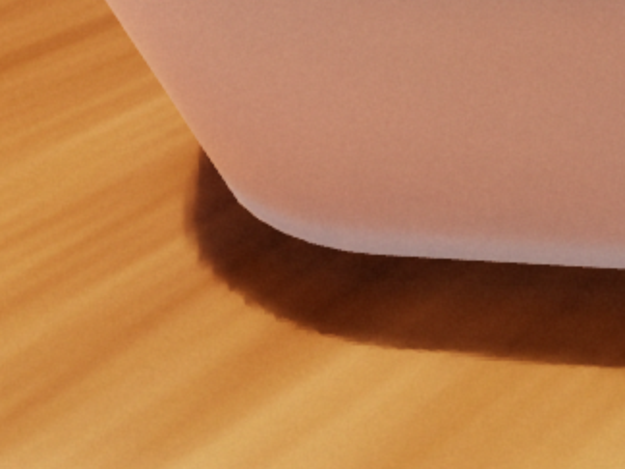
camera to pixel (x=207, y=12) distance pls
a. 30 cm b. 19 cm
b. 19 cm
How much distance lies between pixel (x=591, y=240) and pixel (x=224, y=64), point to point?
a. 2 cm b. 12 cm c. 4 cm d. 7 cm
d. 7 cm
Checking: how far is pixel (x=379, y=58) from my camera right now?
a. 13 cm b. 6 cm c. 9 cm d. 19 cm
d. 19 cm
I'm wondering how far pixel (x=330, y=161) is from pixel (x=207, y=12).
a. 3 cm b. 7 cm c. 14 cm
a. 3 cm
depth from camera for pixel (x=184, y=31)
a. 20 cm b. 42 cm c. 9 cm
a. 20 cm
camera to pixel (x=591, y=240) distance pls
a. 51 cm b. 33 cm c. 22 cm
c. 22 cm
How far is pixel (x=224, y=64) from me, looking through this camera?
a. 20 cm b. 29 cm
a. 20 cm
